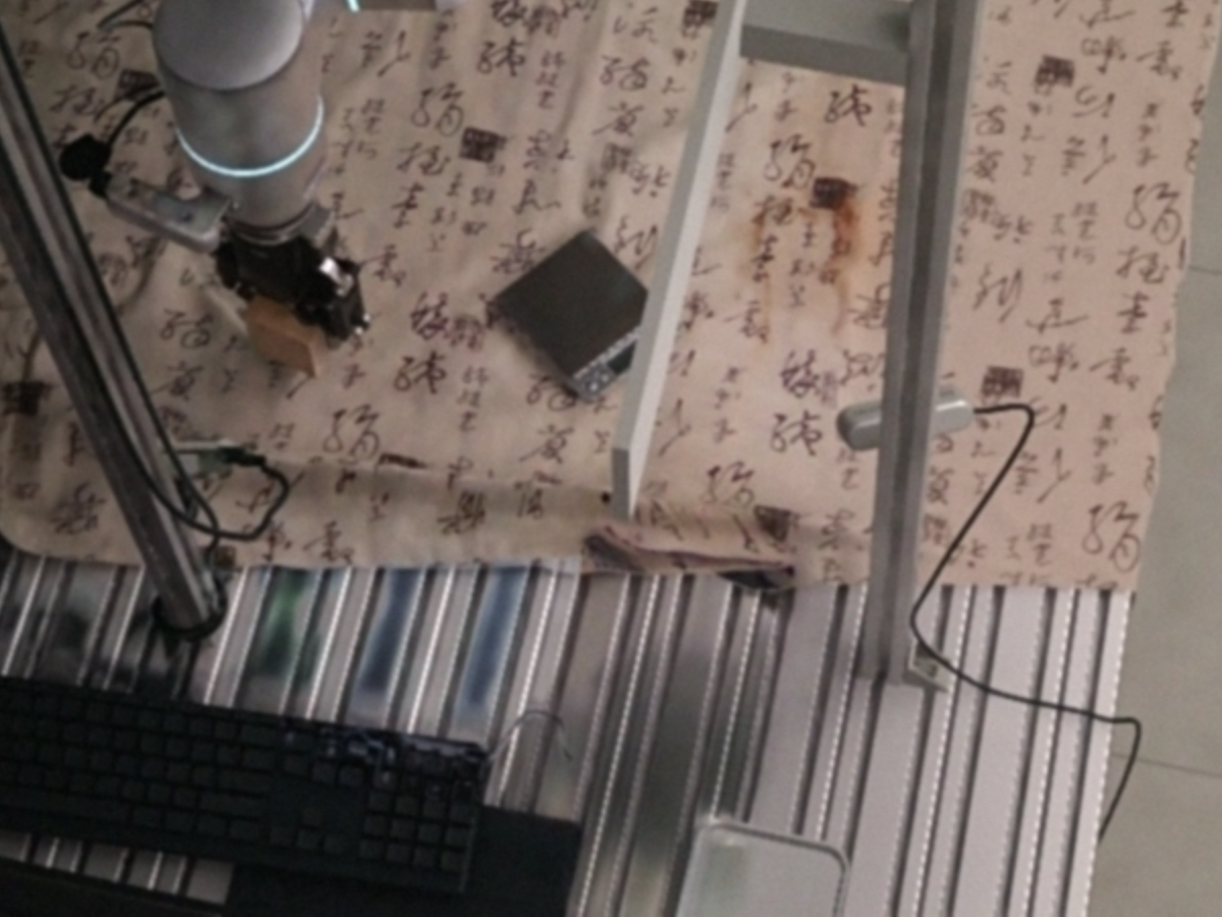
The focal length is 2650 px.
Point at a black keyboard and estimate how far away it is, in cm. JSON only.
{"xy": [247, 795], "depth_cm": 199.6}
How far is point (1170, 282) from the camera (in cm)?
221.4
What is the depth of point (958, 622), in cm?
208.0
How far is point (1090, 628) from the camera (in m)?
2.079
